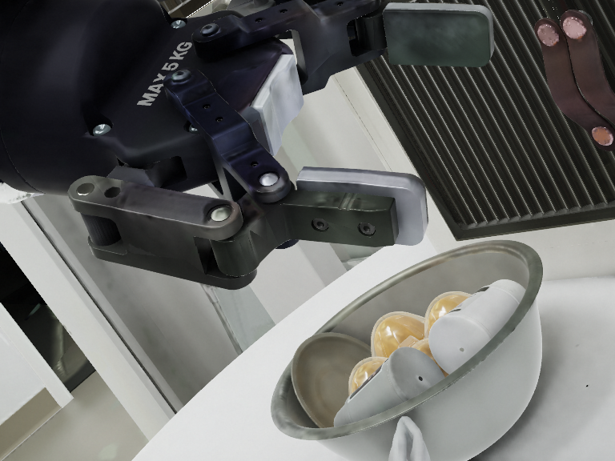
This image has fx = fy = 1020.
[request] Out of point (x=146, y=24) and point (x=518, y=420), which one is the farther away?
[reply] Point (x=518, y=420)
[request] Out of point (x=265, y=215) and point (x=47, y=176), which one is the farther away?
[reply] Point (x=47, y=176)
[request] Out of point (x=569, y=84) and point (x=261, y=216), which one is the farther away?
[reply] Point (x=569, y=84)
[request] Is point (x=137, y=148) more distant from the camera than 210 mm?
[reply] Yes
